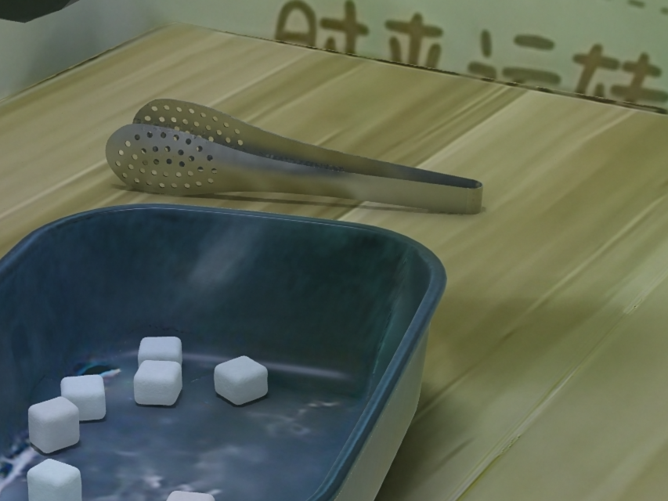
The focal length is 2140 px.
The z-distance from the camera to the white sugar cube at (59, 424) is 30.9 inches.
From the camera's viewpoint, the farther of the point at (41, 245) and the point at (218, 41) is the point at (218, 41).
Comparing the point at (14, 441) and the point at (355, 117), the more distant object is the point at (355, 117).
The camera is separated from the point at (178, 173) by 41.5 inches.
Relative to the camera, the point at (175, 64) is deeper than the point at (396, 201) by 7.9 inches.
